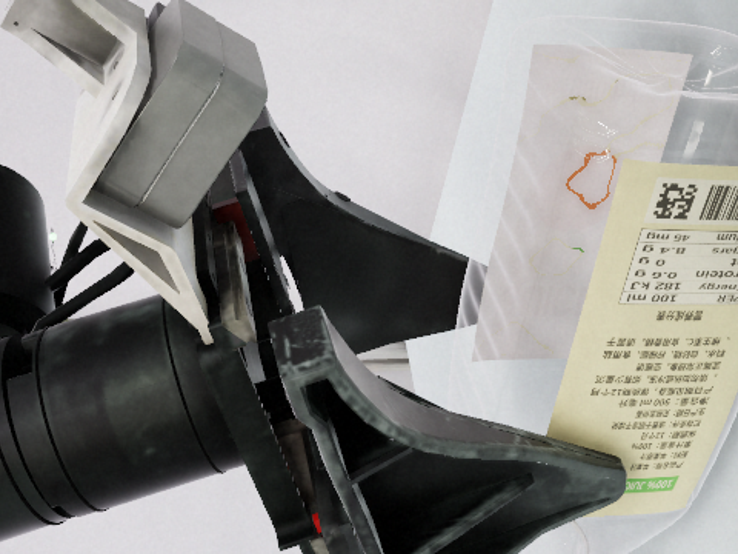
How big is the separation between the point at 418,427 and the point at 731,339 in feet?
0.317

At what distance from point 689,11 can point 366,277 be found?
14.8 centimetres

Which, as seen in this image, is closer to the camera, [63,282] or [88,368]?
[88,368]

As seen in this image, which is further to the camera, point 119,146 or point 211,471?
point 211,471

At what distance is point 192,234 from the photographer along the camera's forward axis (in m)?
0.251

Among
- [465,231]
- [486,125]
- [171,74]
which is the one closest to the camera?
[171,74]

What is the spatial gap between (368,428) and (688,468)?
0.115 m

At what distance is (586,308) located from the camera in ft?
0.800

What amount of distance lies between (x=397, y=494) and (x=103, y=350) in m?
0.090

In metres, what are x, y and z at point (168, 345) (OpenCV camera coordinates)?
(-0.055, 0.019, 0.257)

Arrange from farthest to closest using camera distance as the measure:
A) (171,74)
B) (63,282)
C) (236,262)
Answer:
(63,282) → (236,262) → (171,74)

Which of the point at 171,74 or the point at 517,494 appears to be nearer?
the point at 171,74

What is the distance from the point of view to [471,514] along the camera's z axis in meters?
0.250

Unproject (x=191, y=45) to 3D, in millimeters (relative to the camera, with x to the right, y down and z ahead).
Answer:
(-38, -50, 200)

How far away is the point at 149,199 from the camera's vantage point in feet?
0.697

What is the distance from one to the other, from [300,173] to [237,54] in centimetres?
9.1

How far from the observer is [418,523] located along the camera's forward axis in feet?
0.824

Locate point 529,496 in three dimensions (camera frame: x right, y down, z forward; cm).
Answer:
(4.6, 6.2, 26.2)

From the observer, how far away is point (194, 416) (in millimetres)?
255

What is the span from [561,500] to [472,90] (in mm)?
359

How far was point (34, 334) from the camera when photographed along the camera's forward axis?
0.273 meters

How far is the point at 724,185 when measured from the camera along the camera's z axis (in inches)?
8.86

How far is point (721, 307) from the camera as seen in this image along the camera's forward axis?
0.248 metres
